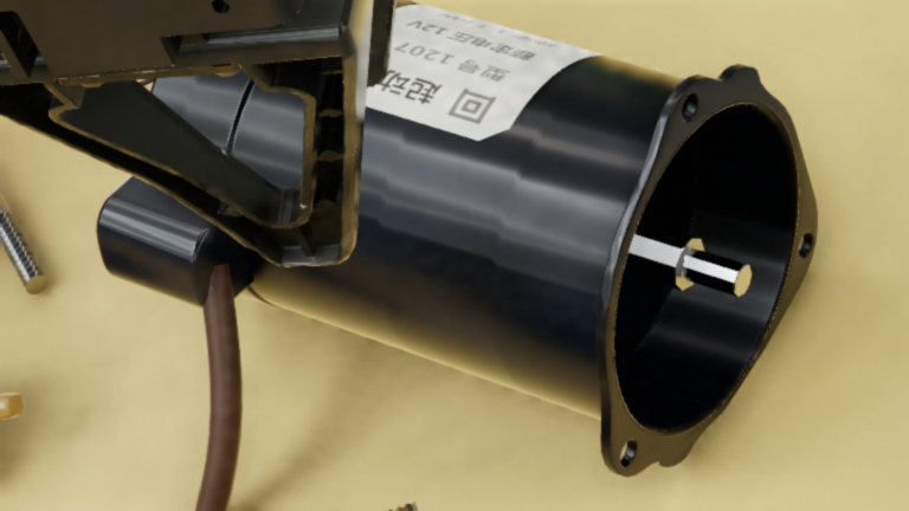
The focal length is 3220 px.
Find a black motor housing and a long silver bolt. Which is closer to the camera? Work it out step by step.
Black motor housing: pixel (539, 263), depth ≈ 55.2 cm
Long silver bolt: pixel (19, 250), depth ≈ 65.8 cm
Depths: 55.2 < 65.8
Answer: black motor housing
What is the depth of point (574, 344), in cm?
55.3
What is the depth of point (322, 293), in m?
0.588
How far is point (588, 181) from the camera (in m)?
0.550
